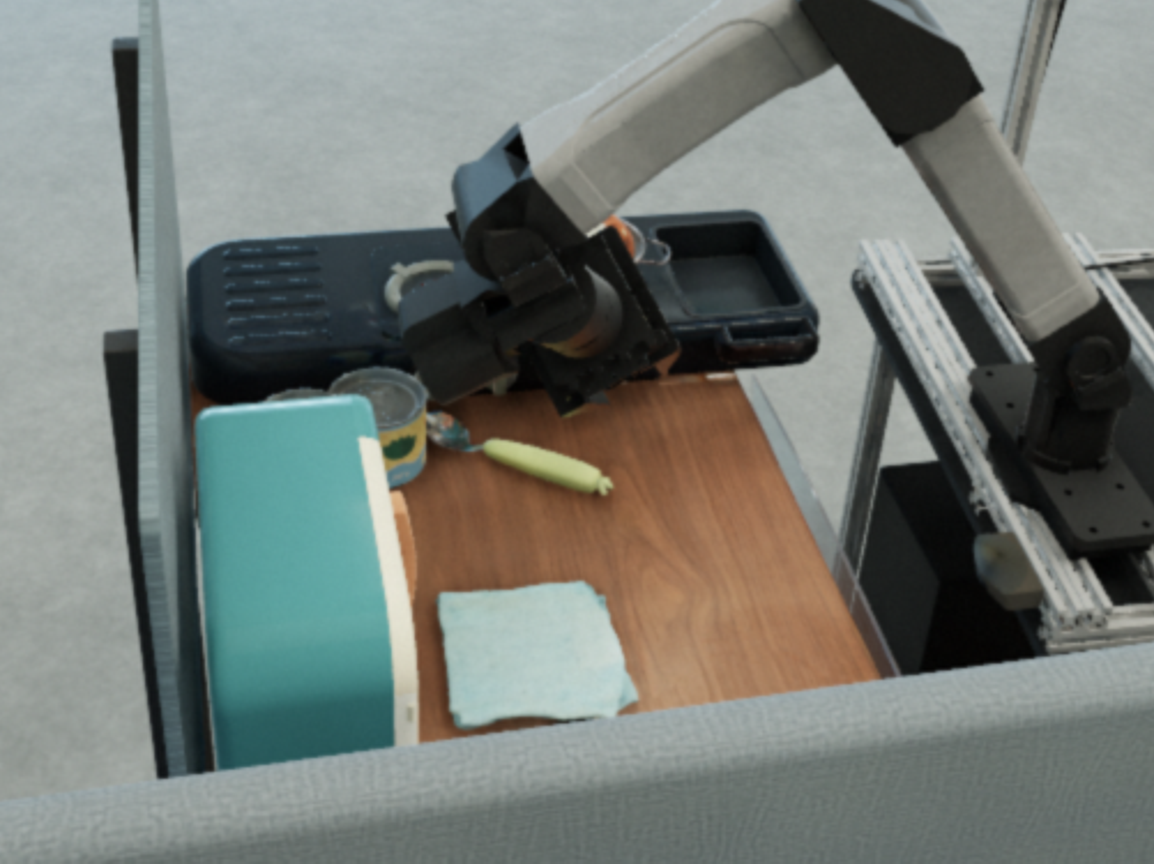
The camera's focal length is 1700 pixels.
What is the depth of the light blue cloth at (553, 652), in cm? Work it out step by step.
Actual size ≈ 10.5 cm
Edge pixels: (446, 662), (619, 647)
Size in pixels = sqrt((619 - 446)^2 + (662 - 647)^2) = 174 px
Distance from the camera = focal length * actual size / size in pixels = 1700 * 10.5 / 174 = 102.6 cm
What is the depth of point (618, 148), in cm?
97.8
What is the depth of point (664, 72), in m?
0.967
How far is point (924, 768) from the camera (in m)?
0.764
